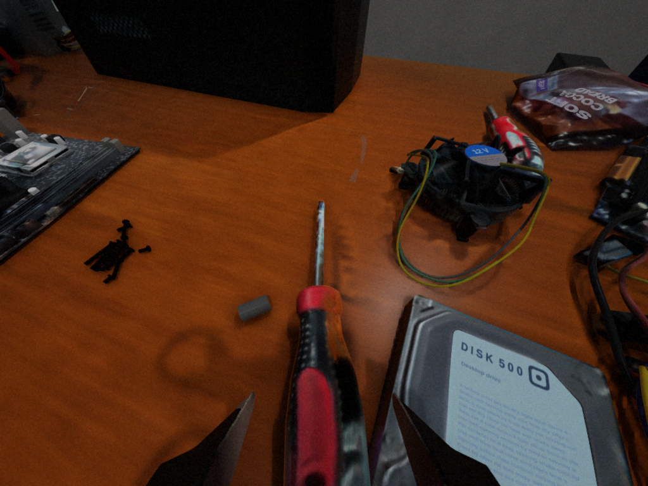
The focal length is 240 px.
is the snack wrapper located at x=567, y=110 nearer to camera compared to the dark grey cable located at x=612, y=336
Nope
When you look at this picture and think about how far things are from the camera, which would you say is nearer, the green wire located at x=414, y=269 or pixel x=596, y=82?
green wire located at x=414, y=269
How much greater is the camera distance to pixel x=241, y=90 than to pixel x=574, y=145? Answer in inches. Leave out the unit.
2.6
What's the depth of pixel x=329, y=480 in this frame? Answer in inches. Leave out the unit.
3.6
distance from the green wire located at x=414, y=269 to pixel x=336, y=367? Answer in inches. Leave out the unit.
4.0
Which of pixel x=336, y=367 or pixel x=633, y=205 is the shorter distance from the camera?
pixel x=336, y=367
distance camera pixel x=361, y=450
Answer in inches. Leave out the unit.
4.0
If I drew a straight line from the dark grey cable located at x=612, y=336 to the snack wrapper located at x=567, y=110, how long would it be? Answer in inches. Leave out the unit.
11.5
